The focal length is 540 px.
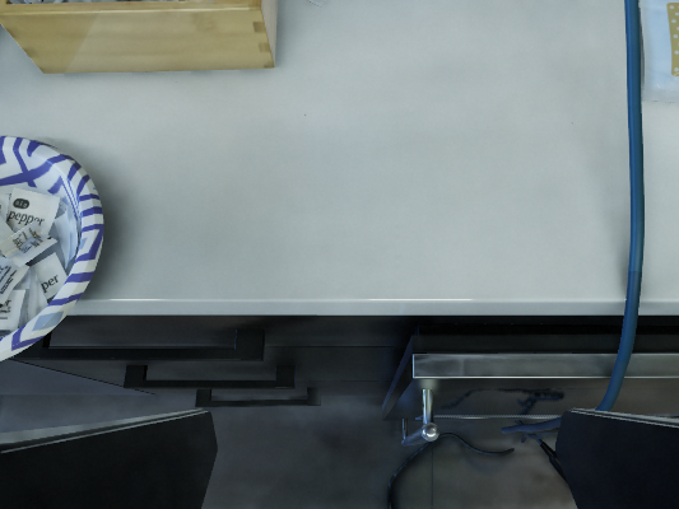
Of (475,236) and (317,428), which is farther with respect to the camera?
(317,428)

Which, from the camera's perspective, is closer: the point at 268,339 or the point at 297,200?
the point at 297,200

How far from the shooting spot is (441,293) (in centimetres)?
35.0

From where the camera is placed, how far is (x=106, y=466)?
6.9cm

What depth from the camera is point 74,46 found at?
39.2cm

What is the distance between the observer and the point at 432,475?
110.9cm

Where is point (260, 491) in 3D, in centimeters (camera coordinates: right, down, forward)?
(-16.1, 48.7, 111.6)

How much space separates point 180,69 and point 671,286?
0.379 meters

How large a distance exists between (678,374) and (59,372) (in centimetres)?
73.4

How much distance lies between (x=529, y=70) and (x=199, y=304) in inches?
11.64

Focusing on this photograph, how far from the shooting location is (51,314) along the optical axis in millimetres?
319

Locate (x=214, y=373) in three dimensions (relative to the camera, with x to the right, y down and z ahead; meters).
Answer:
(-0.172, 0.165, 0.757)

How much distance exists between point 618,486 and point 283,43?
0.401m

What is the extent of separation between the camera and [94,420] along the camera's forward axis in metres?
1.180

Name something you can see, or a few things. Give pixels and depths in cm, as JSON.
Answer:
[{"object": "power cable", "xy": [636, 93], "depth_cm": 33.3}, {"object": "wooden box", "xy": [175, 47], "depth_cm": 39.2}]

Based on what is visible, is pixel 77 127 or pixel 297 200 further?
pixel 77 127

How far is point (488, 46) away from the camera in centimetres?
41.3

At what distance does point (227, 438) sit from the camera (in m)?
1.154
